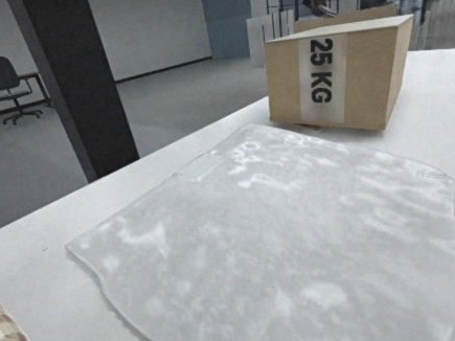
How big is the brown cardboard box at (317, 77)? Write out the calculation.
True size: about 18.7 cm
Endpoints: (266, 82), (403, 71)
Size in pixels = sqrt((403 - 266)^2 + (82 - 71)^2) = 137 px
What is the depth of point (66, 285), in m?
0.167
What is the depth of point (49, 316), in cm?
14.9
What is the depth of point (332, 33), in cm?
27.0
